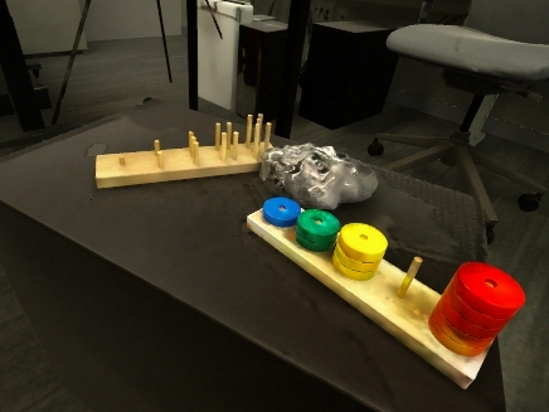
The distance from the yellow disc at pixel x=353, y=245 to the stacking board at pixel x=401, y=295 is 0.052 metres.
Measured point to point, the spot at x=249, y=161 and the red disc at pixel x=471, y=274 are 0.260 metres apart.
In camera coordinates, the spot at x=418, y=289 has a depth of 0.272 metres.
In this image, the depth of the yellow disc at pixel x=353, y=245 is roughly 0.257 metres.
The depth of the red disc at pixel x=471, y=274 is 0.217 metres.
The range from the camera to the stacking board at pixel x=401, y=295 is 0.260 metres.
The spot at x=249, y=161 lies at roughly 0.406 metres from the camera.
The green disc at pixel x=312, y=229 has a depth from the camera of 0.283 metres.
